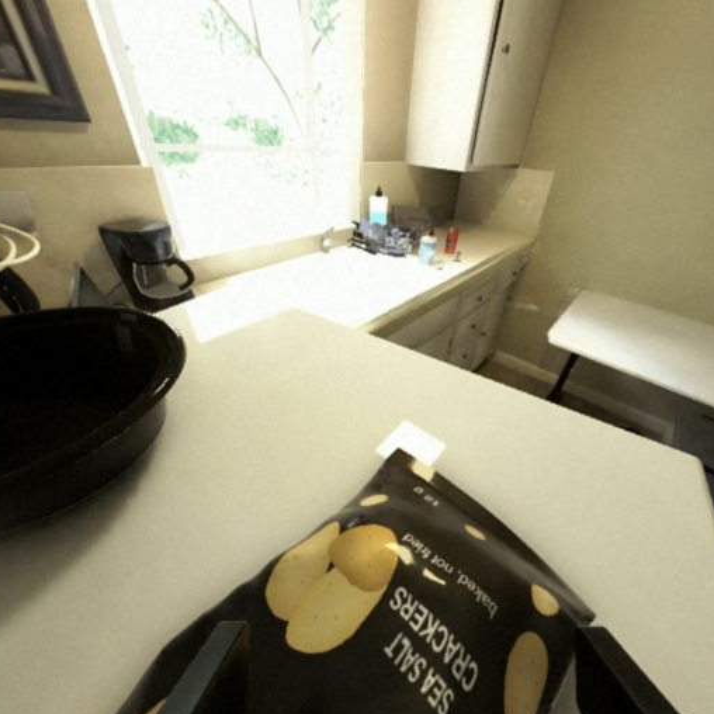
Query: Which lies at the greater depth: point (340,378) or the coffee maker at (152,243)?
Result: It would be the coffee maker at (152,243).
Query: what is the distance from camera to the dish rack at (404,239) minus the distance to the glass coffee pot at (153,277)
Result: Estimated 24.6in.
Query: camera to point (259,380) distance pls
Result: I'd estimate 11.4in.
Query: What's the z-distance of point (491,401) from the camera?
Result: Point (491,401) sits about 10.3in away.
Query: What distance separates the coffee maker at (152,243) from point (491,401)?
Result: 38.8in
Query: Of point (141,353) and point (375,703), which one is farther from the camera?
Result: Point (141,353) is deeper.
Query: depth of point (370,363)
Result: That's 12.1in.
